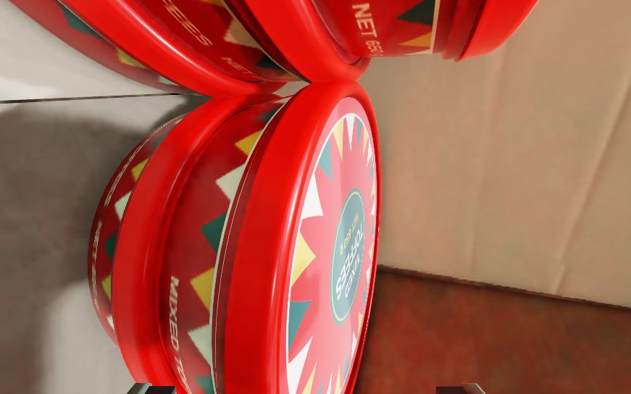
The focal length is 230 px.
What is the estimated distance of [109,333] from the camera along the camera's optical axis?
121 millimetres

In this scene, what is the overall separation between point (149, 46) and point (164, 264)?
0.092 meters

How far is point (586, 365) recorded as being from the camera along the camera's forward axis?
208 millimetres

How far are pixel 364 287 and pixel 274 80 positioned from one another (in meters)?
0.206

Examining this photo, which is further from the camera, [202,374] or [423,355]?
[423,355]

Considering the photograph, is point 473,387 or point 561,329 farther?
point 561,329

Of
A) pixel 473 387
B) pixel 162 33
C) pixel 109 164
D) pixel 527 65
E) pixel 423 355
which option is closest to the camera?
pixel 473 387

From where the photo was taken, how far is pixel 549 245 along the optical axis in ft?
0.804

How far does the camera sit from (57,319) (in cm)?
11.7

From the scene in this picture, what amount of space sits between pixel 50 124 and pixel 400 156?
0.888 feet

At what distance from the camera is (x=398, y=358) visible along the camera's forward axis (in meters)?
0.224

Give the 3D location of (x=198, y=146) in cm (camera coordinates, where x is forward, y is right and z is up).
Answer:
(11.3, -5.9, 2.6)

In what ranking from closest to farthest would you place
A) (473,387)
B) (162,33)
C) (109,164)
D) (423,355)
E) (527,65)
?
(473,387), (162,33), (109,164), (527,65), (423,355)

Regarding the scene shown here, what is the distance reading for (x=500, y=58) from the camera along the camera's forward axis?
0.202m

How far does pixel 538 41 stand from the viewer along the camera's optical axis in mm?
191

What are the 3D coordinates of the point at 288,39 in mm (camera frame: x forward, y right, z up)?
(82, -10, 57)

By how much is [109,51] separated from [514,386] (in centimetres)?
34.9

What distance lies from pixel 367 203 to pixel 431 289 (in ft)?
0.492

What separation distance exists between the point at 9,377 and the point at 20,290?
41 millimetres

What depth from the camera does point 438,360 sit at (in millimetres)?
220

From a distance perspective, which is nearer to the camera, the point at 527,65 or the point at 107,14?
the point at 107,14

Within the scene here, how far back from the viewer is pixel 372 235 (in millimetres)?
267

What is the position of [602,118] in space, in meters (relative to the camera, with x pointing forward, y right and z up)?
(0.196, 0.222, 0.062)
